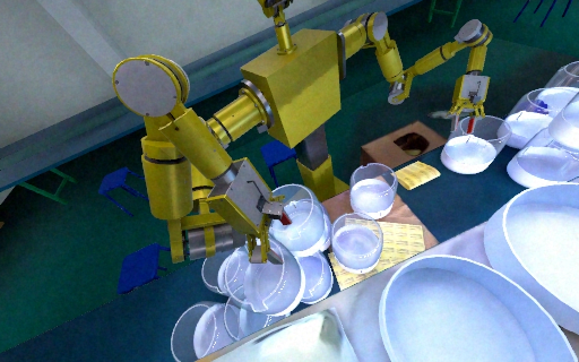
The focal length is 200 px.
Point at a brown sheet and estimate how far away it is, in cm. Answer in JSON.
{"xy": [403, 217], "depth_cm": 83.1}
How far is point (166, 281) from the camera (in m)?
0.946
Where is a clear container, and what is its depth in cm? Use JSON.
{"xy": [460, 149], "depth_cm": 80.0}
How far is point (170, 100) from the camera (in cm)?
23.1
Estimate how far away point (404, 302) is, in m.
0.315
